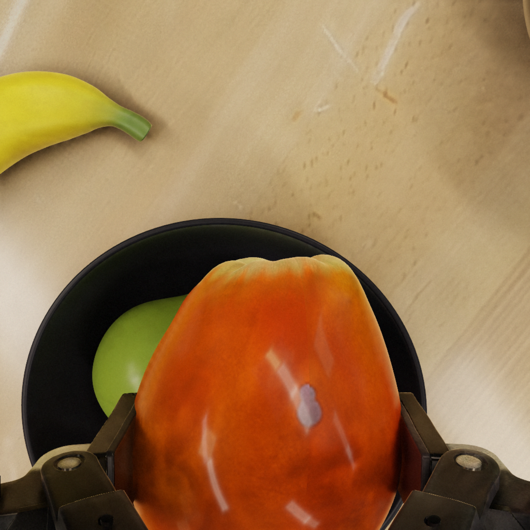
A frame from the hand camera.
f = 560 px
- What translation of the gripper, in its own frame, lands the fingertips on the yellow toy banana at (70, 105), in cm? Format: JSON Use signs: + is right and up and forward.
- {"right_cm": -8.6, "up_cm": 10.1, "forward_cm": 9.7}
